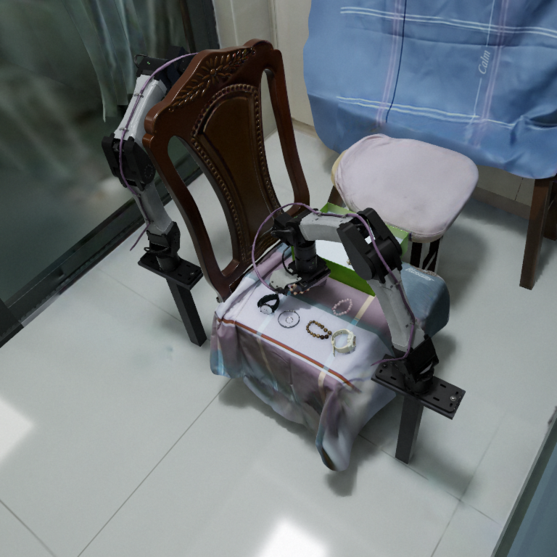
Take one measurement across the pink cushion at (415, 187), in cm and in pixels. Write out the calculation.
Physical size ~ 41.9 cm
Opposite edges: (344, 150), (461, 211)
Apparent size = sqrt((461 - 344)**2 + (211 - 150)**2) = 132 px
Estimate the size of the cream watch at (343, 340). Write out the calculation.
Physical size ~ 6.5 cm
Opposite edges: (332, 344), (356, 337)
Apparent size = sqrt((356 - 332)**2 + (344 - 337)**2) = 25 px
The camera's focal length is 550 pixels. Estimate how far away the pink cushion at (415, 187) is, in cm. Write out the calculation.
Depth = focal length * physical size / apparent size = 550 * 41.9 / 132 = 174.6 cm
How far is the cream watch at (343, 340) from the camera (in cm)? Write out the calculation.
Depth = focal length * physical size / apparent size = 550 * 6.5 / 25 = 143.0 cm
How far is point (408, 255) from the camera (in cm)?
215.3
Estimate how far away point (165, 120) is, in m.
1.168
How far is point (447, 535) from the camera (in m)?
1.517
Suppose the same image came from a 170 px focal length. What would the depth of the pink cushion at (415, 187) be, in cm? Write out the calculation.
Depth = focal length * physical size / apparent size = 170 * 41.9 / 132 = 54.0 cm
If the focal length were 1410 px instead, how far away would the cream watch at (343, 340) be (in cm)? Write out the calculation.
Depth = focal length * physical size / apparent size = 1410 * 6.5 / 25 = 366.6 cm
